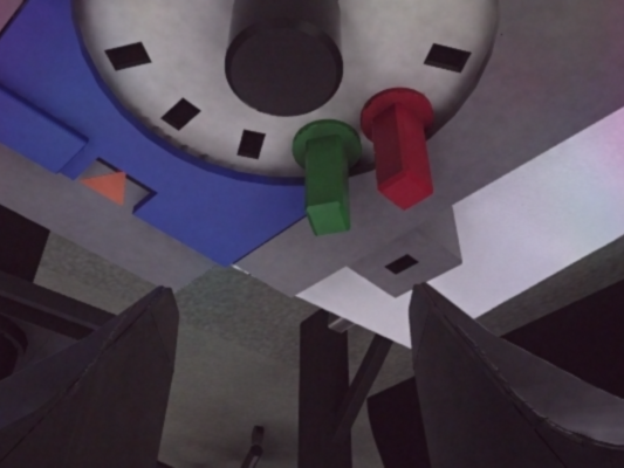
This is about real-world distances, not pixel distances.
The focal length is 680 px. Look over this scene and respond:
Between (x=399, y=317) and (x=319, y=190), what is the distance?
195mm

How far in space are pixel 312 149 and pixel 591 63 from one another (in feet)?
0.308

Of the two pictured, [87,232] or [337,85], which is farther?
[87,232]

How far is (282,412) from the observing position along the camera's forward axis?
1.989m

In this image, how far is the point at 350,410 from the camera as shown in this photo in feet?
4.543

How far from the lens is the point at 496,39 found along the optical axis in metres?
0.205

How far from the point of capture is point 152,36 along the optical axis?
21.6cm

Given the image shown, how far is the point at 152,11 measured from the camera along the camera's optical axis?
0.684 ft

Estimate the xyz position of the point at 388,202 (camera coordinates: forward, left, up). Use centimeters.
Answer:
(26.0, -2.9, 1.2)

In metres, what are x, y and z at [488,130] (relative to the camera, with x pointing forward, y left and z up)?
(0.233, -0.060, 0.035)

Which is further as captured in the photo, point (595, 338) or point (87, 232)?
point (595, 338)

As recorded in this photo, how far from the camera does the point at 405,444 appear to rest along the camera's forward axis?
148.9 centimetres

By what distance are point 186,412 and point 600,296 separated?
1.217 metres

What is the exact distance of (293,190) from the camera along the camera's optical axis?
0.254 metres

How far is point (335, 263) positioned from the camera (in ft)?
0.948

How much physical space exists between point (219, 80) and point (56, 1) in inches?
2.22

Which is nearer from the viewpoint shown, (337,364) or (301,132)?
(301,132)
